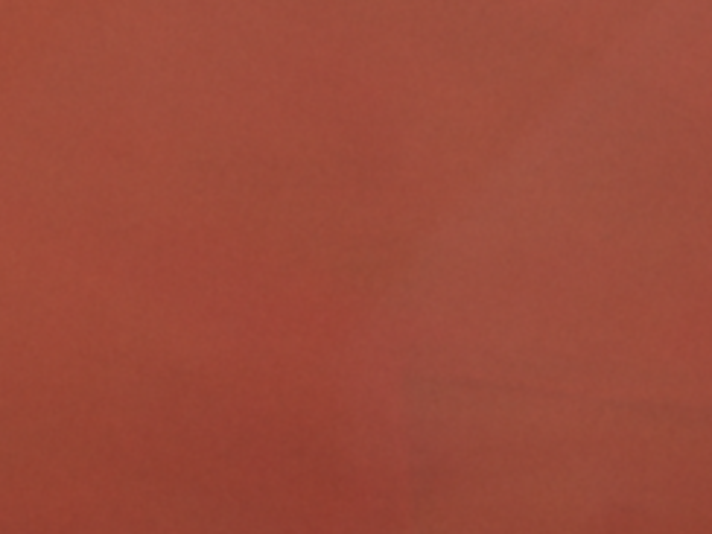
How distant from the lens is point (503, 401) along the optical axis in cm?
7.7

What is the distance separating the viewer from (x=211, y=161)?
0.076 metres

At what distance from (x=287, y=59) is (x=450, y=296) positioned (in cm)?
1.1

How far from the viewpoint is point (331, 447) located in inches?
3.03

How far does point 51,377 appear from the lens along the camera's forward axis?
7.6 centimetres

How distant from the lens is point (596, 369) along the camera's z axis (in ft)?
0.253

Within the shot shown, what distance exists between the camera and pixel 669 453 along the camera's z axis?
77 mm

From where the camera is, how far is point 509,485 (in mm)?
77

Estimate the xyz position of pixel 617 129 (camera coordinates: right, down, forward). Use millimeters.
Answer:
(10, -5, 76)

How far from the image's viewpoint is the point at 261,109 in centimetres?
7.6

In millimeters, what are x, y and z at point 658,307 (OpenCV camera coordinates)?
(12, 2, 77)

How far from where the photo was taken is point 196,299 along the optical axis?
0.250 feet

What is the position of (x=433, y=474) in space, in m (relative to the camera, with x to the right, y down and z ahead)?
(0.003, 0.008, 0.077)

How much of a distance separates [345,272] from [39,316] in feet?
0.039
